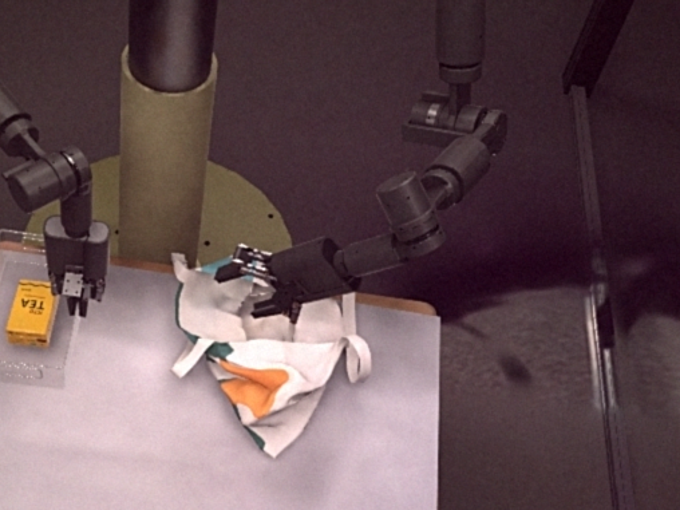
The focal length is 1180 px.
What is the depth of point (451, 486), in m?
2.65
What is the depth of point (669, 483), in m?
2.74
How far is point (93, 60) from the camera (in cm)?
325.7
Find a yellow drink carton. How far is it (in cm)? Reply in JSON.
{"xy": [35, 297], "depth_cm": 193.1}
